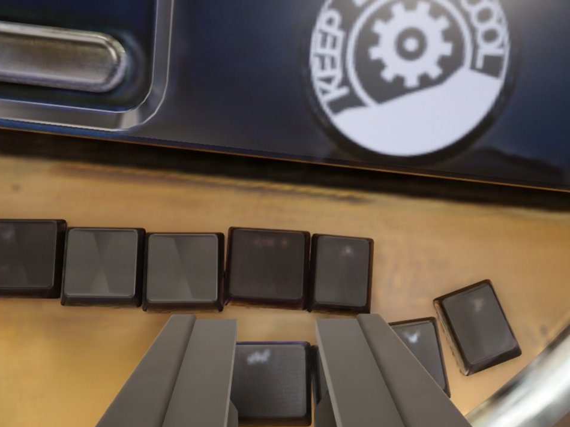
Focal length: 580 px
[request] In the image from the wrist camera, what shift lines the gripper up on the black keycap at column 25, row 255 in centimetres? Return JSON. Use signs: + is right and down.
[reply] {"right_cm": -5, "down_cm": -2}
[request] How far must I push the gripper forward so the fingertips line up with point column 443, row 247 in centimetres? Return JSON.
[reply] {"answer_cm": 3}
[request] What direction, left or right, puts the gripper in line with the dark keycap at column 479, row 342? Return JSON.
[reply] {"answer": "right"}
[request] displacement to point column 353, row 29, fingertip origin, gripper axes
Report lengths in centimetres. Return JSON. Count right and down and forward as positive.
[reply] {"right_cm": 1, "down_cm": -6, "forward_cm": 1}
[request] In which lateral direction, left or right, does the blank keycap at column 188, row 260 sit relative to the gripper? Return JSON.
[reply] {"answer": "left"}
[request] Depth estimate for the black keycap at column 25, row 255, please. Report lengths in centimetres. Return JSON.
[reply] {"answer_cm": 13}
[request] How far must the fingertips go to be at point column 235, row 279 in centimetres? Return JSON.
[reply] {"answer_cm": 3}
